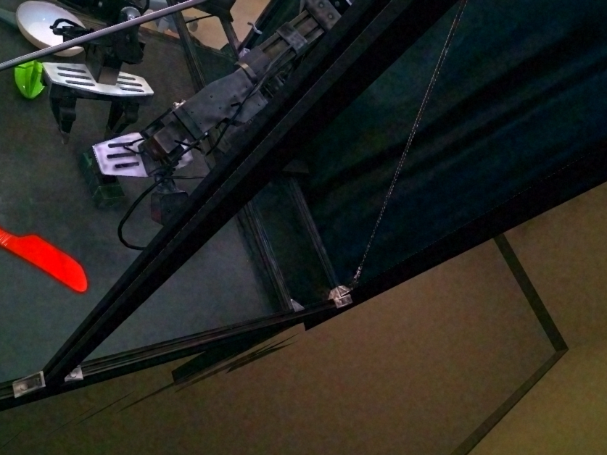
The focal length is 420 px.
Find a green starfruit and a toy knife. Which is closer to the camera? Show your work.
Green starfruit: pixel (25, 85), depth ≈ 69.3 cm
Toy knife: pixel (33, 245), depth ≈ 60.5 cm
Comparison: 60.5 < 69.3
Closer: toy knife
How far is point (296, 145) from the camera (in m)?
0.199
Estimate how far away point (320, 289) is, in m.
0.949
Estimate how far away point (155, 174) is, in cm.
59.3
